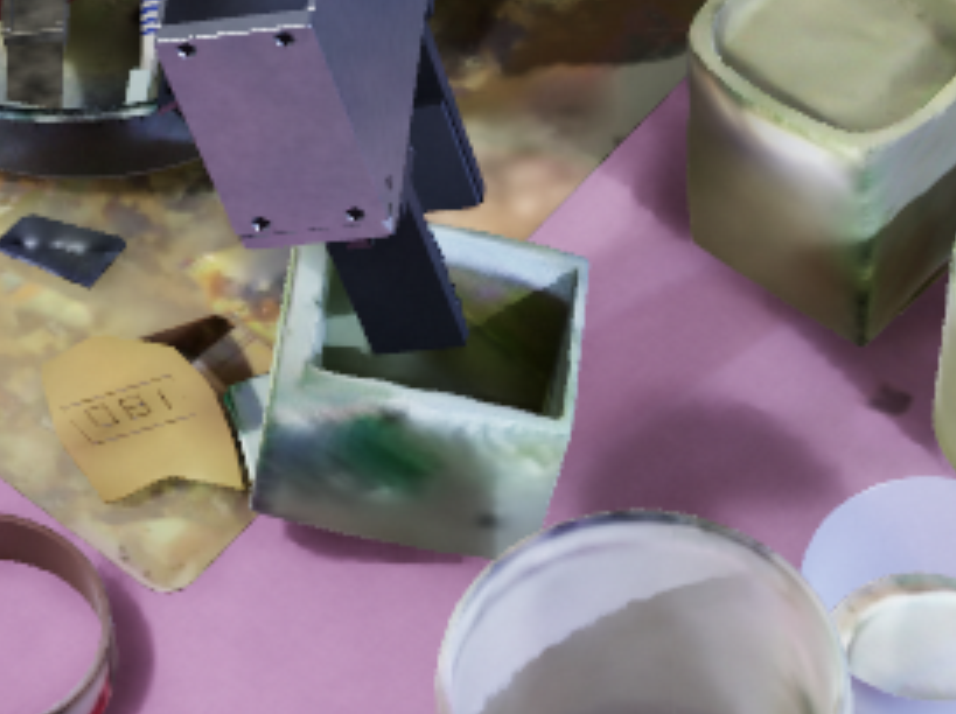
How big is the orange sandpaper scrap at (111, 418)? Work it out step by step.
Physical span ≈ 5.3 cm
Endpoints: (52, 425), (219, 407)
Span in pixels = sqrt((219 - 52)^2 + (425 - 407)^2) = 168 px
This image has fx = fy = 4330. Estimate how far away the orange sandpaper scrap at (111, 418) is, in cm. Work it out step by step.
Distance from the camera = focal length * physical span / span in pixels = 4330 * 5.3 / 168 = 136.6 cm
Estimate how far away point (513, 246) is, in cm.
129.6
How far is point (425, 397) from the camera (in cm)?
125.6
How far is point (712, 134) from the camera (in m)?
1.336
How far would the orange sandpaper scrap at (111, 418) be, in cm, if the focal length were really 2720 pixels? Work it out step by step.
Distance from the camera = focal length * physical span / span in pixels = 2720 * 5.3 / 168 = 85.8 cm
